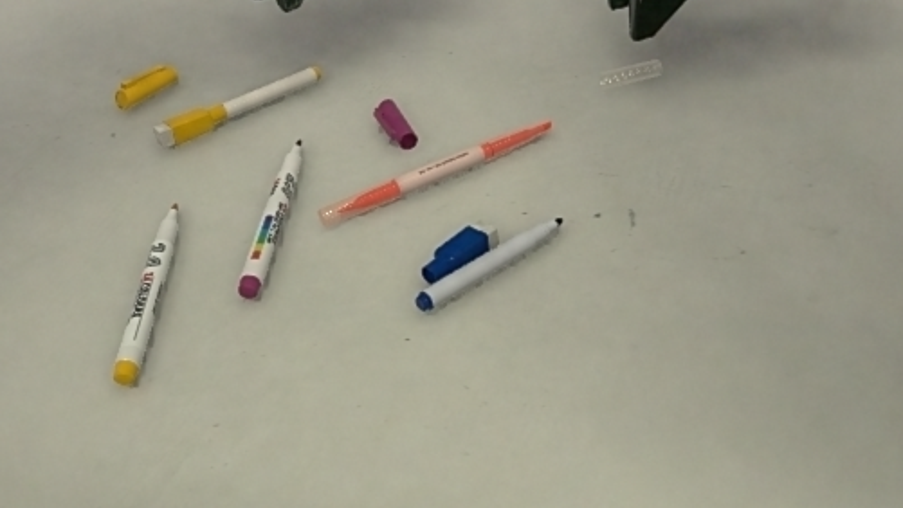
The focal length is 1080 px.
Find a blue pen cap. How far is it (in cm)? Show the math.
Position in the image: (474, 240)
Edge pixels: (421, 272), (497, 227)
Span in the image = sqrt((497 - 421)^2 + (272 - 227)^2) = 88 px
Physical span ≈ 4.2 cm
Distance from the camera = focal length * physical span / span in the image = 1080 * 4.2 / 88 = 51.5 cm
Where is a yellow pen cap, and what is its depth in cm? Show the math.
Position in the image: (148, 85)
Edge pixels: (115, 101), (173, 68)
Span in the image = sqrt((173 - 115)^2 + (101 - 68)^2) = 67 px
Physical span ≈ 4.2 cm
Distance from the camera = focal length * physical span / span in the image = 1080 * 4.2 / 67 = 67.7 cm
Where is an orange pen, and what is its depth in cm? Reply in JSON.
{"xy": [327, 213], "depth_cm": 52.7}
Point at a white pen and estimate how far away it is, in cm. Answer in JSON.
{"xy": [525, 244], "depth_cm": 49.1}
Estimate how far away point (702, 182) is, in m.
0.527
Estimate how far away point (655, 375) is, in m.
0.423
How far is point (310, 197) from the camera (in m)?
0.556
